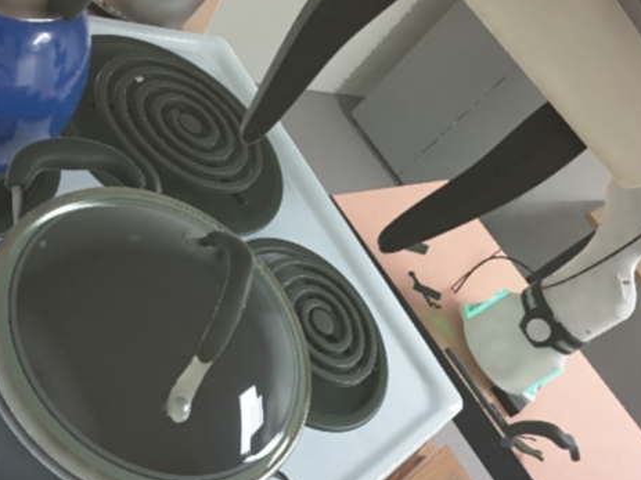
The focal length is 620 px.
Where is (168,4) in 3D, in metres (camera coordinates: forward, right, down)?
(0.682, -0.168, -0.260)

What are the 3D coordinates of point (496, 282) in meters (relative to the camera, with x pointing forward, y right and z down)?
(1.258, 0.359, 0.087)

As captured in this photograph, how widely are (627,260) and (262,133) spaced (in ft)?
2.51

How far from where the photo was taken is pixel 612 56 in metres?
0.24

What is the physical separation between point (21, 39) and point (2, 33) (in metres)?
0.01

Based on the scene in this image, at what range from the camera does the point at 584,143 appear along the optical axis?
0.867ft

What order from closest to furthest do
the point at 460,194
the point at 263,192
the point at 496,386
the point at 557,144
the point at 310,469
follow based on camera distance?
the point at 557,144
the point at 460,194
the point at 310,469
the point at 263,192
the point at 496,386

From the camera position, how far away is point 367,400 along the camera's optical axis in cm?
55.3

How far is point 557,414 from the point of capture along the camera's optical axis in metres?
1.08

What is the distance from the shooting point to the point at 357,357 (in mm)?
549

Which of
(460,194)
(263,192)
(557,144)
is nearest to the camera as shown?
(557,144)

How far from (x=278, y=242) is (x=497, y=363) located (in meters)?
0.50

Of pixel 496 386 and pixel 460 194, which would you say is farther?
pixel 496 386

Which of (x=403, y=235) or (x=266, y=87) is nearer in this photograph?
(x=266, y=87)

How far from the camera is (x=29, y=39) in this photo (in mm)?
336

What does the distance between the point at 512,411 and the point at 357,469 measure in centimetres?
54.1

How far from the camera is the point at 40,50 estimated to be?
0.34m

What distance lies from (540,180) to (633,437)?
1170mm

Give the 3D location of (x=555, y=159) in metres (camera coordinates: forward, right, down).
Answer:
(0.273, 0.104, -0.036)

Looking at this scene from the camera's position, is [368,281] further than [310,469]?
Yes

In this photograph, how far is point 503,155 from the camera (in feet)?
0.93

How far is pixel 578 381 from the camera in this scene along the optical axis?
122.6cm

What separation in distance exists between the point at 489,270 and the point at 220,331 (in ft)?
3.54
